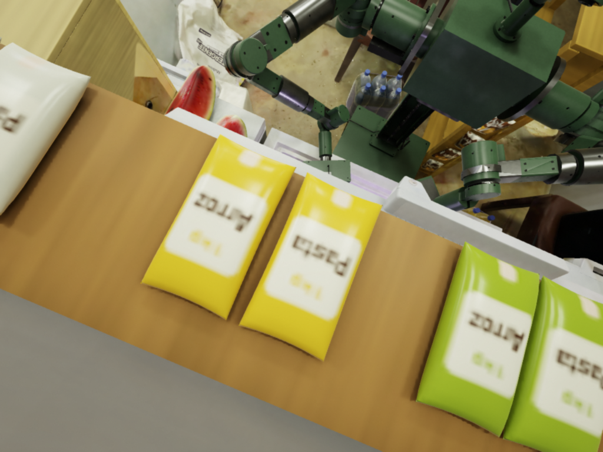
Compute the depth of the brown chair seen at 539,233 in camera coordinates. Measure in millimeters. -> 1192
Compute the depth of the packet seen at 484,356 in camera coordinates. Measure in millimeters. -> 262
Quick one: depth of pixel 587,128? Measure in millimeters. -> 635
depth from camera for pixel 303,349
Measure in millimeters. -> 262
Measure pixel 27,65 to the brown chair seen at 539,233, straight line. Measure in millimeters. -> 1793
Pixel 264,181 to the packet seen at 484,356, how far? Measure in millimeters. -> 317
